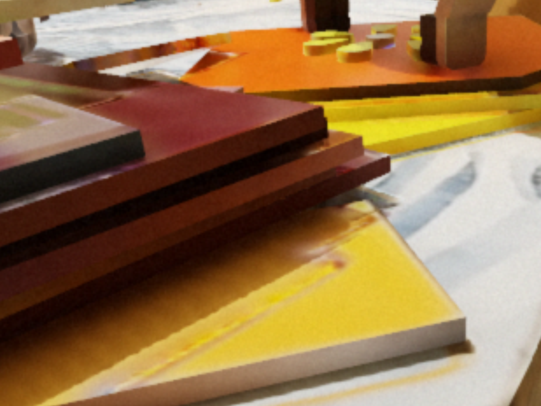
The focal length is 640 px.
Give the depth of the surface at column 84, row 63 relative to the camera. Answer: Roughly 207 mm.
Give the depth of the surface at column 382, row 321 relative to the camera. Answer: Roughly 98 mm.
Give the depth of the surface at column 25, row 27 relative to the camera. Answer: Roughly 326 mm.
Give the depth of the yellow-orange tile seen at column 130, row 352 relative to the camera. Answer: Roughly 99 mm.
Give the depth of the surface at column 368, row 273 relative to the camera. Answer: Roughly 111 mm.
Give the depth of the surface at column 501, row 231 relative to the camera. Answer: Roughly 130 mm.
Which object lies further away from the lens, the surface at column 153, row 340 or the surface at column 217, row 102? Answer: The surface at column 217, row 102.
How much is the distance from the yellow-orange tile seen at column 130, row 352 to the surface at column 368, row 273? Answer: Roughly 40 mm.
